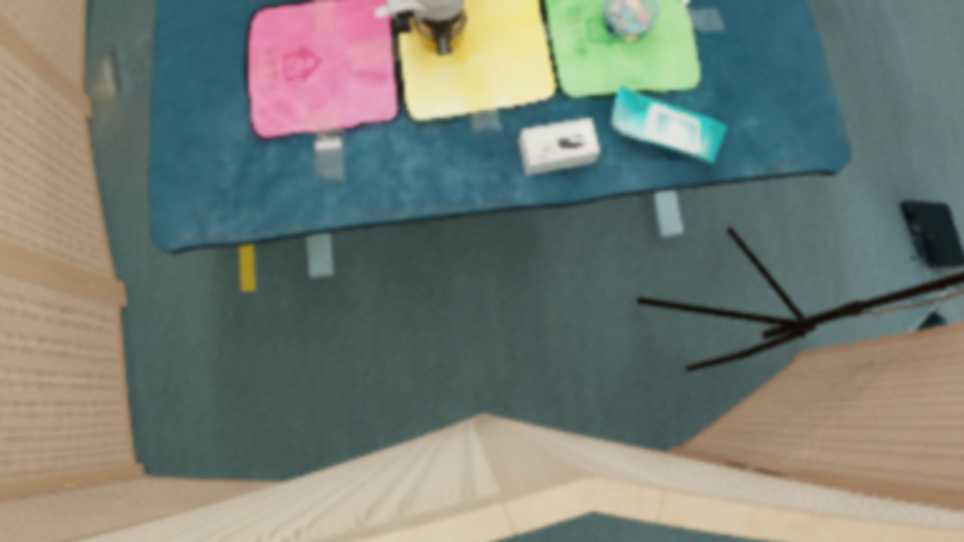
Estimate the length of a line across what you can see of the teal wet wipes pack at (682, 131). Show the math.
Actual span ≈ 20.9 cm
Edges: (615, 107), (720, 145)
Apparent span = √((720 - 615)² + (145 - 107)²) = 112 px
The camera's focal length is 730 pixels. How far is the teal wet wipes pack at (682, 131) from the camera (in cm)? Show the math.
Depth = focal length · actual span / apparent span = 730 · 20.9 / 112 = 136.2 cm
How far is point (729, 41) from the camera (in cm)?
140.0
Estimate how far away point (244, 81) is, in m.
1.342
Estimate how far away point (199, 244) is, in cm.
126.6
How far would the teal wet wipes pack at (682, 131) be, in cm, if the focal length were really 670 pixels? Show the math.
Depth = focal length · actual span / apparent span = 670 · 20.9 / 112 = 125.0 cm
